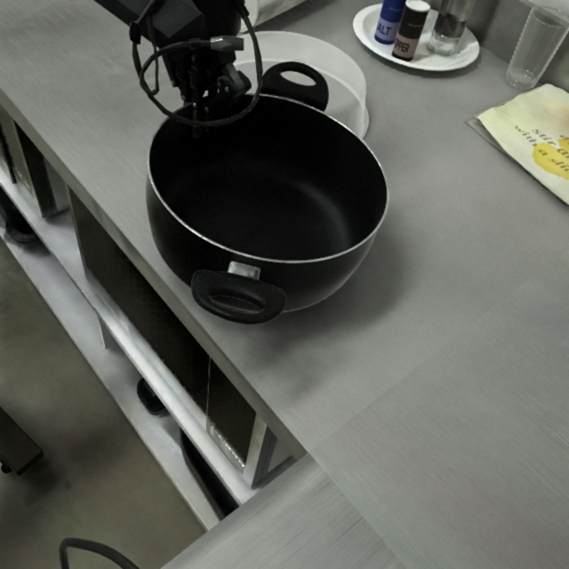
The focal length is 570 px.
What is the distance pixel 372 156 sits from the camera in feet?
2.026

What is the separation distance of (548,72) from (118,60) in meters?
0.718

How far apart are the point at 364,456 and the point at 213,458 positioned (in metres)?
0.462

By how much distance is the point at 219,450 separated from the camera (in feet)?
3.090

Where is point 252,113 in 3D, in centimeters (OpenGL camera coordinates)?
(-3.7, 19.8, -65.8)

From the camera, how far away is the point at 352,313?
0.632 meters

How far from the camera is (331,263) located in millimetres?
521

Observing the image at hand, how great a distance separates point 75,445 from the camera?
1418mm

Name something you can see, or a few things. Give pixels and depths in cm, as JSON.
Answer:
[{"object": "mill", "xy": [452, 20], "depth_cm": 96.3}, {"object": "clear drinking glass", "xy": [527, 52], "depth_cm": 92.9}, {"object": "pepper shaker", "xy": [412, 27], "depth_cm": 93.3}, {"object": "black pot", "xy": [299, 187], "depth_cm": 70.7}]

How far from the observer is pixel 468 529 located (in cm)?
50.1

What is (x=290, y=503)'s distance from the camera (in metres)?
0.495

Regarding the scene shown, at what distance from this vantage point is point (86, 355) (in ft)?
4.675

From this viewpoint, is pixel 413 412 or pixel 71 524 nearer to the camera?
pixel 413 412

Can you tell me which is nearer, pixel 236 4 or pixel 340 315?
pixel 236 4

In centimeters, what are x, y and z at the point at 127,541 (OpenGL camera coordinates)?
(-35.8, -58.6, -129.8)

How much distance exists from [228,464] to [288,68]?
0.612m

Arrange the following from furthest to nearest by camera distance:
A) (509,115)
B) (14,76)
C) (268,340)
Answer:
(509,115), (14,76), (268,340)

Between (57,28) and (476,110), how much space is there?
26.91 inches
